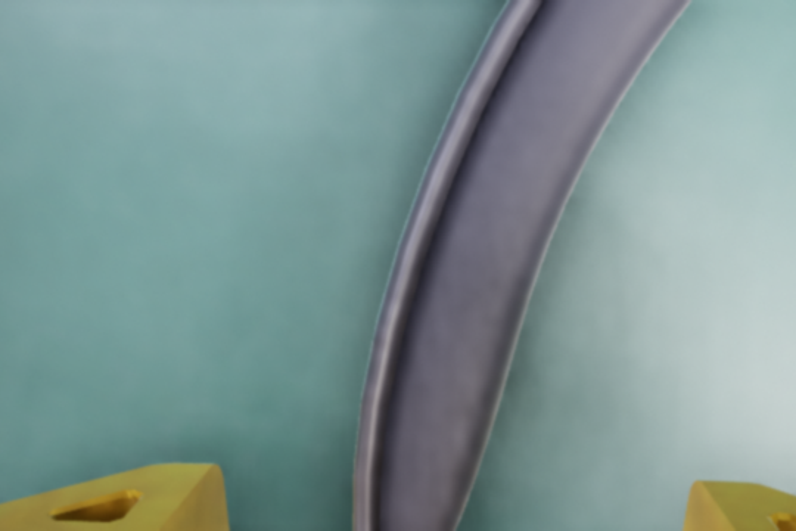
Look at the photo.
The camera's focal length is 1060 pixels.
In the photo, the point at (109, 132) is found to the left of the gripper.
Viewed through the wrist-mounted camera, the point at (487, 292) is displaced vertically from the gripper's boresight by 2.0 centimetres up.
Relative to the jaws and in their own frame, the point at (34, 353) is 4.6 centimetres left, 0.0 centimetres up and 2.3 centimetres forward.
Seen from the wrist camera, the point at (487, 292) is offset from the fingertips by 0.3 centimetres right.
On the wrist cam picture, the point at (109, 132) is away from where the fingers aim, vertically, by 2.3 centimetres up.
